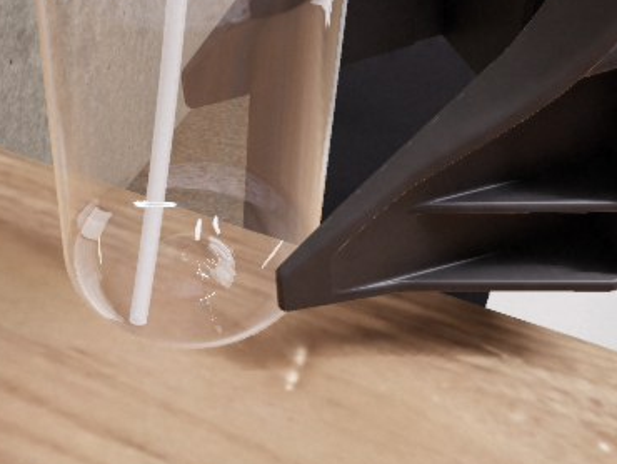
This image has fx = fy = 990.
### Less than 0.09 meters between the lens and point (257, 454)?
no

### How far is point (466, 202) from me, looking through this camera? Roughly is fine.
0.20 meters

### is point (20, 5) nearer to camera compared to point (347, 84)
no

### How far are point (20, 5) and point (347, 84) from each other? Roughly is fine.
0.71 meters

### Give me the depth of point (577, 94). Roughly is fine.
0.20 meters

### how far away is point (184, 356) from the camera in this shot
Roughly is fine.
0.23 meters

